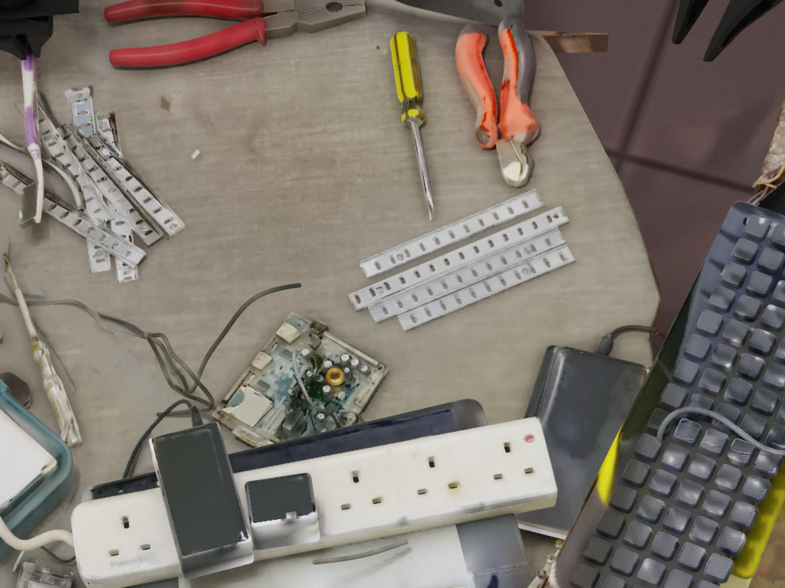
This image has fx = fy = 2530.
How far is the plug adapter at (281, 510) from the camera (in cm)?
174.9
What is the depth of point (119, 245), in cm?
200.9
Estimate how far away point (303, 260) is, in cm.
200.3
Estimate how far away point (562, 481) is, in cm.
188.0
